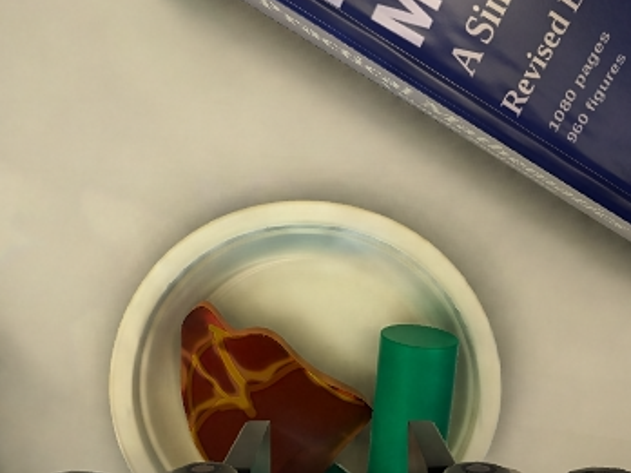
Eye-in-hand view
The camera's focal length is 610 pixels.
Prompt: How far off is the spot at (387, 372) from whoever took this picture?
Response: About 21.3 cm.

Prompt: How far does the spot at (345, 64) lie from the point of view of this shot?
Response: About 22.6 cm.

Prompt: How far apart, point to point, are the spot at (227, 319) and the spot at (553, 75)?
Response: About 14.6 cm.

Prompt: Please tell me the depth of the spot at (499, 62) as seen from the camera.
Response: About 18.4 cm.

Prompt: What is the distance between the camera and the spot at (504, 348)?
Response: About 24.0 cm.

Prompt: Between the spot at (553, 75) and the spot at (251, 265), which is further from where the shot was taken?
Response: The spot at (251, 265).

